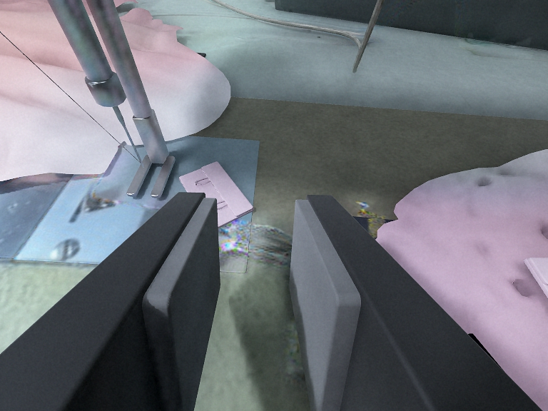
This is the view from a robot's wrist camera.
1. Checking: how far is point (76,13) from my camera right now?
62 mm.
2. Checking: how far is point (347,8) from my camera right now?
265 mm.
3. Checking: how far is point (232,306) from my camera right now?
84 mm.
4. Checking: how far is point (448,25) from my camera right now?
256 mm.
